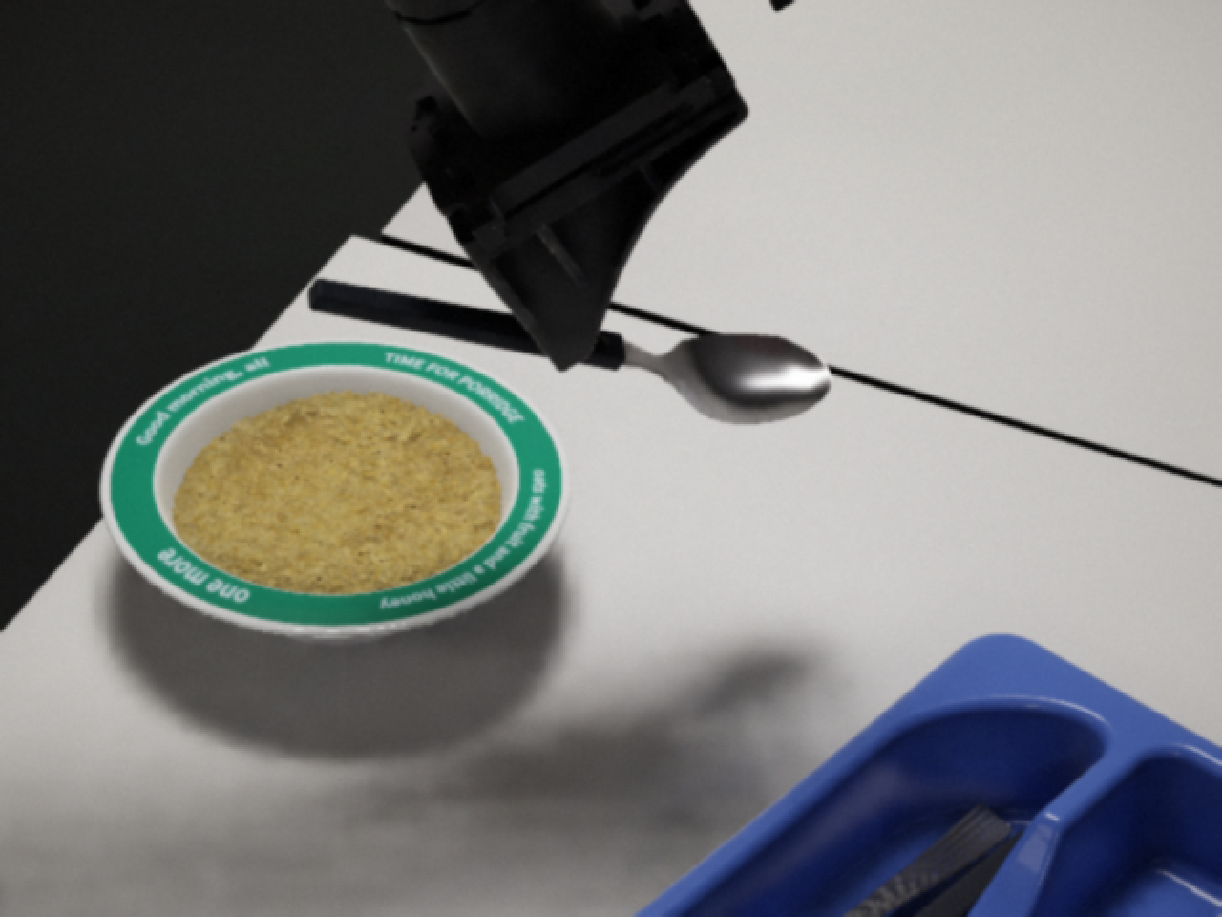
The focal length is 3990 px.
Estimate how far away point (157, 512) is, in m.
1.400
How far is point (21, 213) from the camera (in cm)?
288.7
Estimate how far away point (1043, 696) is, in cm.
133.7
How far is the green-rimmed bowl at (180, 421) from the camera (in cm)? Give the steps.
Physical size: about 16.6 cm
Opposite edges: (105, 520), (568, 462)
Size in the image = sqrt((568 - 105)^2 + (520 - 462)^2) = 467 px
Distance = focal length * physical size / size in the image = 3990 * 16.6 / 467 = 141.8 cm
